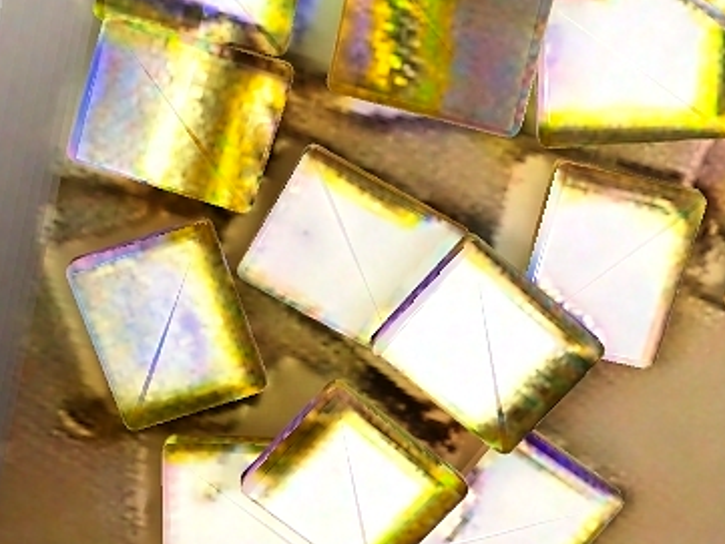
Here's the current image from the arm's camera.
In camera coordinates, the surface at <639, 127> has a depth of 27.0 centimetres.
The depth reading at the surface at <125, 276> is 27.5 centimetres.
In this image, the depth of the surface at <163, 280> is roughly 27.5 centimetres.
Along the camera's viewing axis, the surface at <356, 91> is 26.3 centimetres out.
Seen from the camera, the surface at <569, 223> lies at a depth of 27.4 centimetres.
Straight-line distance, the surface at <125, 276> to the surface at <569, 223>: 7.6 centimetres.
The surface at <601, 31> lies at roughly 26.5 centimetres from the camera.
